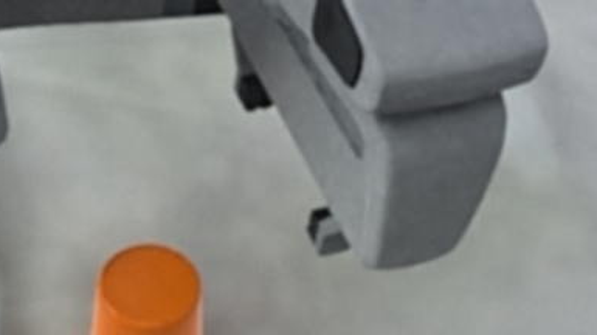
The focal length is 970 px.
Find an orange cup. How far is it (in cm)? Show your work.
Pixel: (138, 309)
Edges: (93, 328), (201, 328)
Size in pixels = 201 - 93 = 108 px
True size: about 5.6 cm
Depth = focal length * true size / size in pixels = 970 * 5.6 / 108 = 50.3 cm
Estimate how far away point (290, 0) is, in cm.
33.1
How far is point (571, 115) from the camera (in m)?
0.69
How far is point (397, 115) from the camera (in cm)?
32.0
